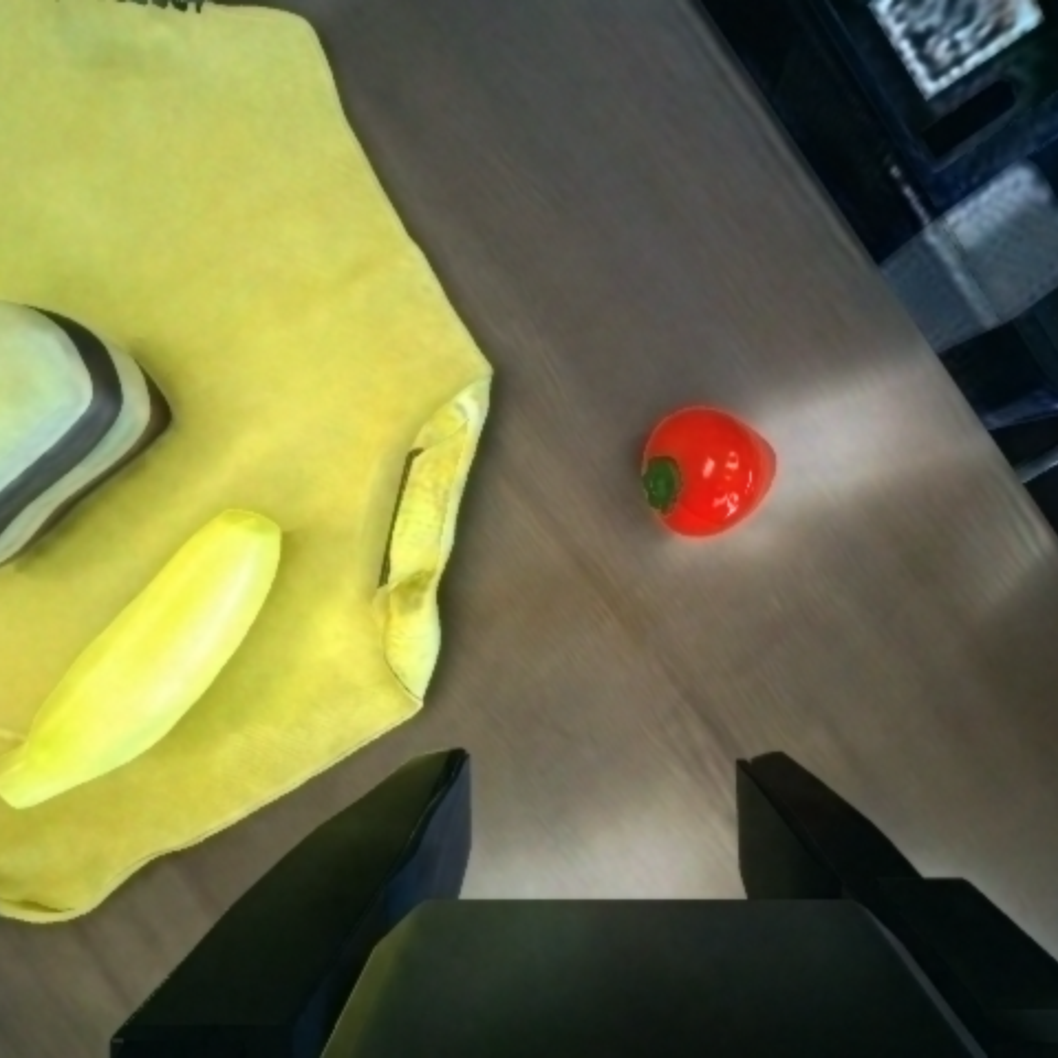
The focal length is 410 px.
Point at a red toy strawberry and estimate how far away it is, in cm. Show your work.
Pixel: (717, 468)
Opposite edges: (667, 526), (738, 420)
Size in the image = √((738 − 667)² + (526 − 420)²) = 128 px
Physical size ≈ 3.8 cm
Depth = focal length × physical size / size in the image = 410 × 3.8 / 128 = 12.2 cm
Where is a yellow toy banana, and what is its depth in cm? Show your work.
Pixel: (195, 629)
Opposite edges: (106, 629), (189, 707)
Size in the image = √((189 − 106)² + (707 − 629)²) = 114 px
Physical size ≈ 3.3 cm
Depth = focal length × physical size / size in the image = 410 × 3.3 / 114 = 11.9 cm
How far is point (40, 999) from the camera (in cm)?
14.6
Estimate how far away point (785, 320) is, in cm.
15.4
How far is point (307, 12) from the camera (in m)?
0.148
